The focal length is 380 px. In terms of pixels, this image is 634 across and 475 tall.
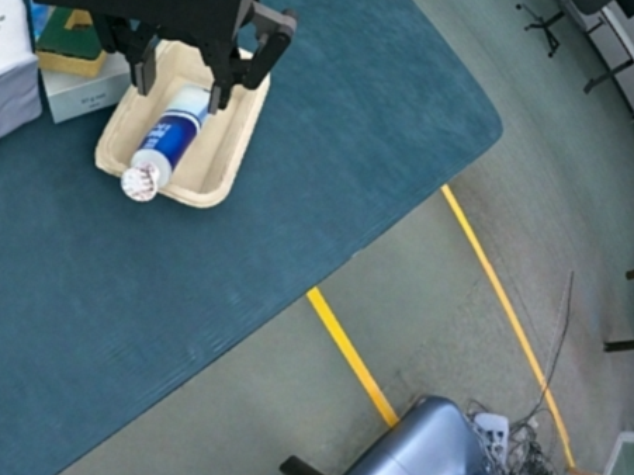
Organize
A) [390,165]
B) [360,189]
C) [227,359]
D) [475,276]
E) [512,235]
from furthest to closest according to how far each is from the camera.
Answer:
[512,235] > [475,276] > [227,359] > [390,165] > [360,189]

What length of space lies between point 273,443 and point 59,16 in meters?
1.14

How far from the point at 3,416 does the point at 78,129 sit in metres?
0.29

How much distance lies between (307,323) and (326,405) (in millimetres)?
274

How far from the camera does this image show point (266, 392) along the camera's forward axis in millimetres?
1071

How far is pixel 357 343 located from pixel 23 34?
121.4 centimetres

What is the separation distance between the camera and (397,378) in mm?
1277

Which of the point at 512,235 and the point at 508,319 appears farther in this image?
the point at 512,235

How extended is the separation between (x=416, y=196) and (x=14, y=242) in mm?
483

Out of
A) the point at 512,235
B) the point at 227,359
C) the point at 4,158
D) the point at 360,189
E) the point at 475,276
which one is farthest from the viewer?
the point at 512,235

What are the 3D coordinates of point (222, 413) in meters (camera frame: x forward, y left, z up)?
(0.998, 0.273, -0.507)

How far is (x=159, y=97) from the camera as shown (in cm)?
37.3

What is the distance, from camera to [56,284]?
0.958 feet

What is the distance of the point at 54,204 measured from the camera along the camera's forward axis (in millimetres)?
307

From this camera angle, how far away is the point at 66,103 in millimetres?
305

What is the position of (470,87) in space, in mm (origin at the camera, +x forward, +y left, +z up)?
(659, -295, 290)

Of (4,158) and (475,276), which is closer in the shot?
(4,158)

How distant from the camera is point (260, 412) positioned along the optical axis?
41.18 inches

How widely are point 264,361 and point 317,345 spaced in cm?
18.1

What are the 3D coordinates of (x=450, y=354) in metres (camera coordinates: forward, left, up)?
(1.411, -0.532, -0.469)

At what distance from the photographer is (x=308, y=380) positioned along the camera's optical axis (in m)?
1.14

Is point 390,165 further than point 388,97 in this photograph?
No

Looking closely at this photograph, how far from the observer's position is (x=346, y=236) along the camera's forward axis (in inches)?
17.37
